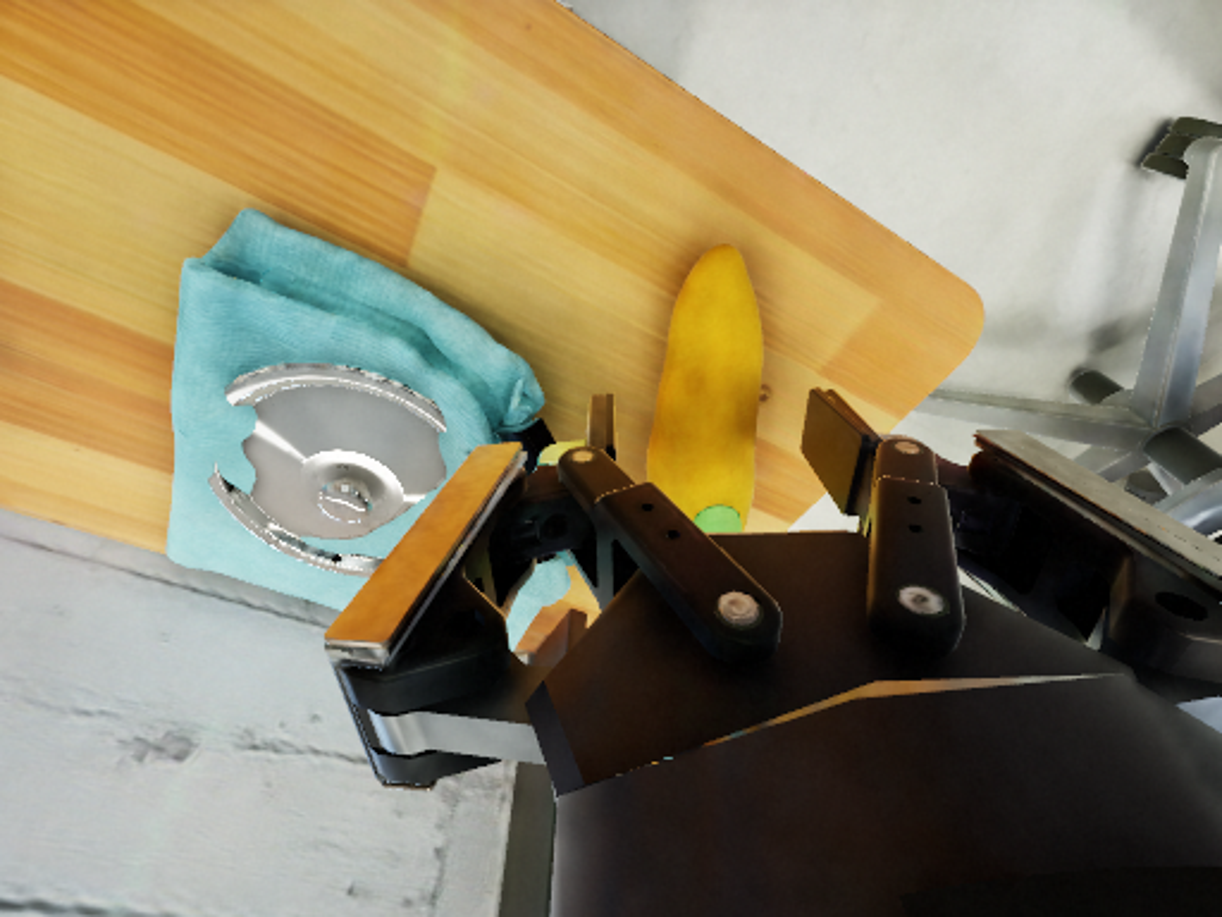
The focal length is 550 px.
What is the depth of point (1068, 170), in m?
0.673
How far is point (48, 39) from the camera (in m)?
0.129
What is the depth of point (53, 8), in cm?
12.6
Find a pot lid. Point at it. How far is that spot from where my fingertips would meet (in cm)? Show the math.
Where the fingertips would meet: pixel (707, 412), depth ~ 17.3 cm
Pot lid: pixel (328, 466), depth ~ 18.8 cm
Forward = object depth - fingertip depth = 18.8 - 17.3 = 1.5 cm
Right of the fingertips ~ -12.7 cm
Down from the fingertips ~ 1.7 cm
Distance = sqrt(forward**2 + right**2 + down**2) = sqrt(1.5**2 + (-12.7)**2 + 1.7**2) = 12.9 cm
